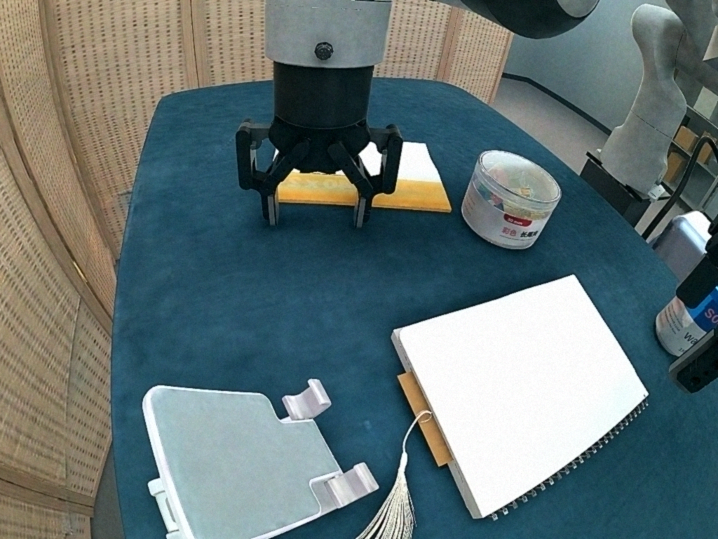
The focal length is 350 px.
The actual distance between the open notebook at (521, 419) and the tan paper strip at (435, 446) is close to 6.6 cm.
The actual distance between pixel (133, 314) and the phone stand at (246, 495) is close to 20.9 cm.
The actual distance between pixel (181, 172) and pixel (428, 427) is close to 39.0 cm.
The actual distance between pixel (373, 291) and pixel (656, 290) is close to 39.7 cm.
